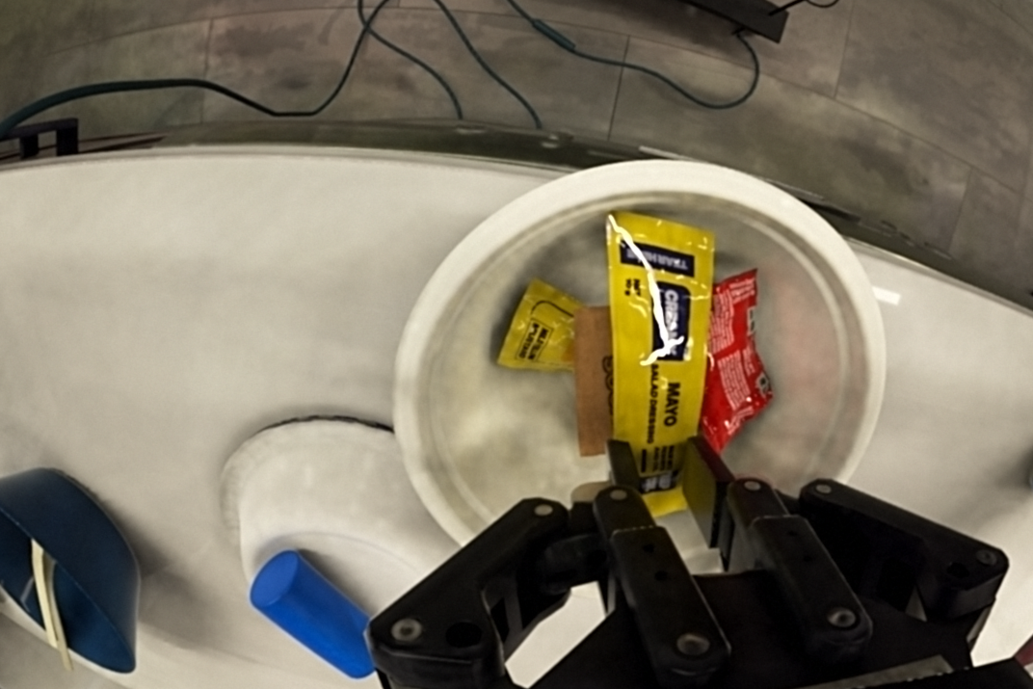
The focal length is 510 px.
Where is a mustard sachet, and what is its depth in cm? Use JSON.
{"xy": [550, 348], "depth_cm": 17.5}
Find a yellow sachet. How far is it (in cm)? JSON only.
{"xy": [678, 314], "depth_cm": 14.1}
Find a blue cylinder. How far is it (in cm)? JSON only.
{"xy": [337, 642], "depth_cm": 17.2}
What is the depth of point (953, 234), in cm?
103.6
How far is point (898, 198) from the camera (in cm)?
99.5
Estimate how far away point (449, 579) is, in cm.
9.0
